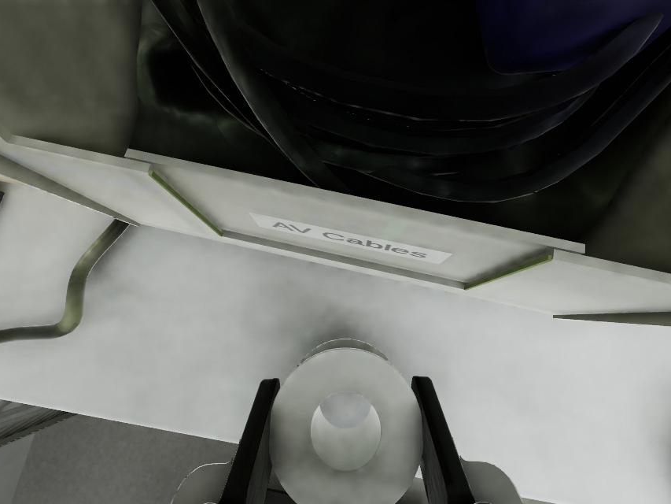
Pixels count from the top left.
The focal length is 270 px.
Question: Which is further off, the small spool at column 351, row 473 or the cord at column 48, row 331?
Answer: The cord, I'd say.

Question: How far does the point at column 458, row 483 lie from the point of view of this shot?
Answer: That's 6.6 cm.

Question: depth of the point at column 41, row 66
Answer: 7.3 cm, roughly.

Question: distance from the small spool at column 351, row 473 to the point at column 282, row 228?
Answer: Roughly 8.1 cm.

Question: From the camera's point of view, is the point at column 75, row 196 or the point at column 462, row 75 farther away?
Answer: the point at column 75, row 196

Question: What's the range from the camera to the point at column 282, row 228?
Answer: I'd estimate 9.0 cm.

